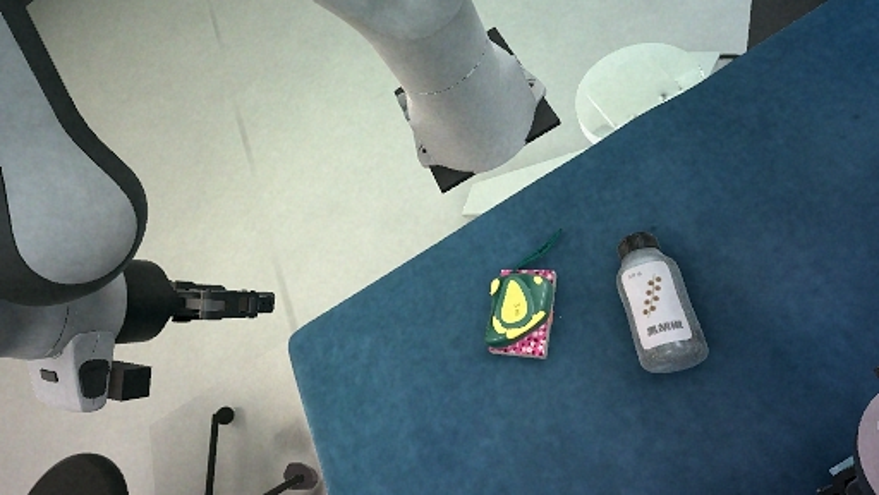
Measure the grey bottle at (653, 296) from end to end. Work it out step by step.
Real size ≈ 11.6 cm
Edge pixels: (638, 249), (679, 371)
Size in the image = √((679 − 638)² + (371 − 249)²) = 129 px
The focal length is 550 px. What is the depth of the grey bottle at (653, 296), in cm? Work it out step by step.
Depth = focal length × real size / size in the image = 550 × 11.6 / 129 = 49.5 cm
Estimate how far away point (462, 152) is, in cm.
67.2
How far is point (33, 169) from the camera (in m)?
0.290
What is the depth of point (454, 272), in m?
0.654
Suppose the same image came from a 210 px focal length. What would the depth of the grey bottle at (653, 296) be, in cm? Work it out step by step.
Depth = focal length × real size / size in the image = 210 × 11.6 / 129 = 18.9 cm
